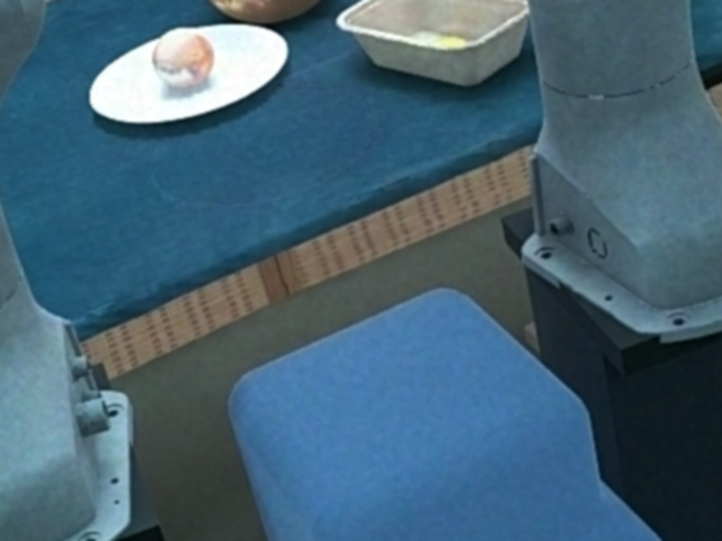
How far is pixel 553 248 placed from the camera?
3.895 ft

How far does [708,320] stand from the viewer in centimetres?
107.9

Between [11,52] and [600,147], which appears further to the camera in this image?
[600,147]

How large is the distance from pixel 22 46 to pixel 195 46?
623 mm

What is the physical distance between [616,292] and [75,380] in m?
0.385

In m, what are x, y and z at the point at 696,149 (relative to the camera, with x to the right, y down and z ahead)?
(0.232, -0.084, 1.096)

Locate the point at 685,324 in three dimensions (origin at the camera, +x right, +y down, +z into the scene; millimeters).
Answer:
(220, 36, 1083)

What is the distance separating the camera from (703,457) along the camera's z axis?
1.252m

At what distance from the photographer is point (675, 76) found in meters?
1.097

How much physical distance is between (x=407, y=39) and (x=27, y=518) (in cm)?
65.5

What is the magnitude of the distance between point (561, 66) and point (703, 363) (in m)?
0.266

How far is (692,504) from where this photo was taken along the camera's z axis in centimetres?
127.3

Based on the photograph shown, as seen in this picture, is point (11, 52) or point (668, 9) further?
point (668, 9)

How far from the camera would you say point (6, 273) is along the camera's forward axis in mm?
1024

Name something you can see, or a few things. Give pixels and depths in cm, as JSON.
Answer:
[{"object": "off-white rectangular open container", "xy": [423, 7], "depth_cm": 159.6}, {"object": "peach coloured ball", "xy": [190, 50], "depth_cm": 156.7}]

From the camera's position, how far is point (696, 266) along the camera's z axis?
3.544 feet

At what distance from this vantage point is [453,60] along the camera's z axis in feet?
4.796
